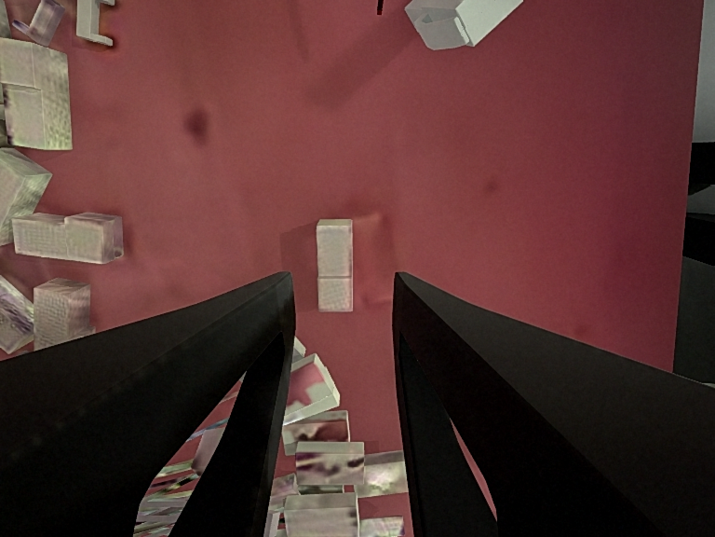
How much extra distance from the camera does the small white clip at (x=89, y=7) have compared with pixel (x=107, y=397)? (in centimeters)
7.1 centimeters
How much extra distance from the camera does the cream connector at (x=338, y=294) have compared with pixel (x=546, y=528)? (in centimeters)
8.7 centimeters
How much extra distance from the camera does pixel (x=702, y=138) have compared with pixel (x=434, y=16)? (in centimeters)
46.4 centimeters
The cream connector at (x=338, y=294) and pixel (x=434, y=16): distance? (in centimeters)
7.0 centimeters
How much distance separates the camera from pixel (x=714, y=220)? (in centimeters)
50.1 centimeters
